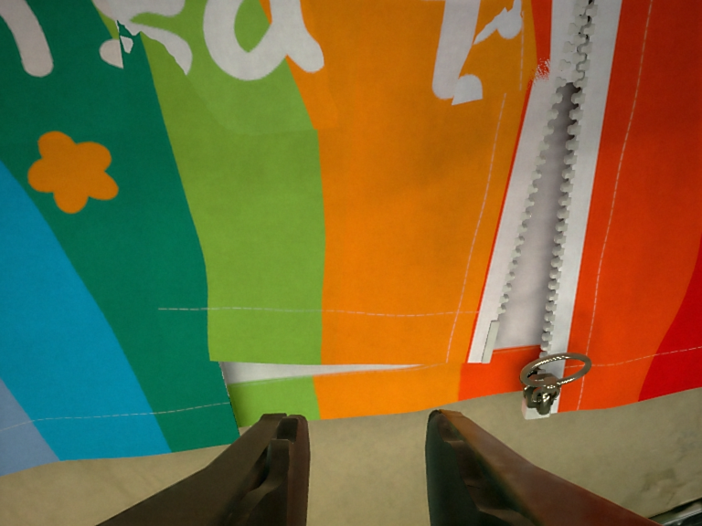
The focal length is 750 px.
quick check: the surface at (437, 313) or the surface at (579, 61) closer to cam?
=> the surface at (579, 61)
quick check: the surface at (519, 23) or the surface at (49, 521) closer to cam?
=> the surface at (519, 23)
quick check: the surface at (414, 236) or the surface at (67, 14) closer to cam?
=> the surface at (67, 14)
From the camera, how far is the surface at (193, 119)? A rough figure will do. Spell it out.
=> sixteen centimetres
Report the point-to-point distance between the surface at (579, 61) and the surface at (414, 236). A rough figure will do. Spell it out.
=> five centimetres
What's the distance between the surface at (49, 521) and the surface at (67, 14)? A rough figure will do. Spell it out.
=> twenty centimetres
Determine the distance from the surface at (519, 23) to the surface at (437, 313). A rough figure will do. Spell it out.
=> eight centimetres
